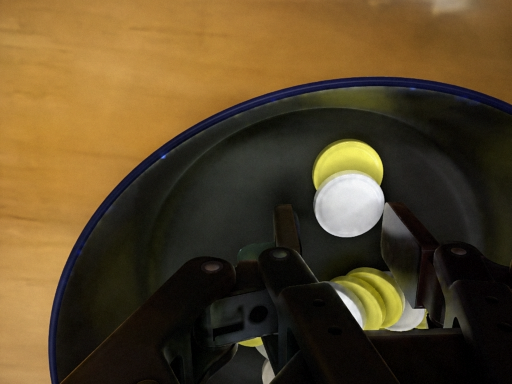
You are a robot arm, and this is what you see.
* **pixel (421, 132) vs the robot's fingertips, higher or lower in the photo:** higher
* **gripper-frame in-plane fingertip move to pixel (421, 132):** 3 cm right, then 3 cm up
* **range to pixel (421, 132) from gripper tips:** 5 cm
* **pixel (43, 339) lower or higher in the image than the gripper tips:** lower
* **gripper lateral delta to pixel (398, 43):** 2 cm right
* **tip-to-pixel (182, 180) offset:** 6 cm left, then 2 cm up, then 1 cm forward
